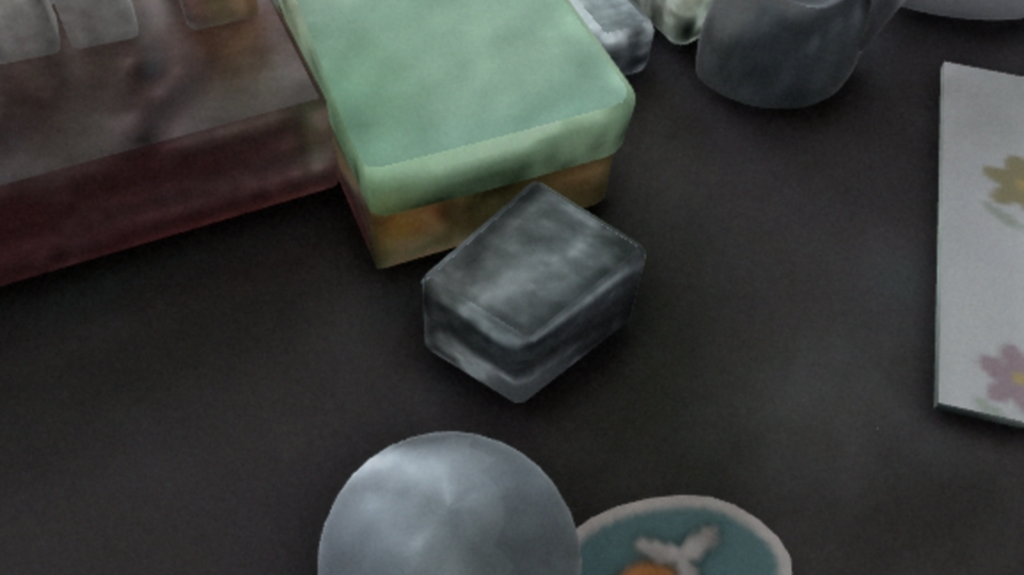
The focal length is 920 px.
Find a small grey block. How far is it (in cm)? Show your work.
Pixel: (501, 283)
Opposite edges: (450, 363), (609, 225)
Apparent span = √((609 − 450)² + (363 − 225)²) = 211 px
Actual span ≈ 5.8 cm
Depth = focal length × actual span ÷ apparent span = 920 × 5.8 ÷ 211 = 25.3 cm
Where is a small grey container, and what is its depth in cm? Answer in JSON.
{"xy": [799, 27], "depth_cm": 30.2}
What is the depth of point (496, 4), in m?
0.29
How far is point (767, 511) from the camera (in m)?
0.24
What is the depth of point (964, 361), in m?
0.26
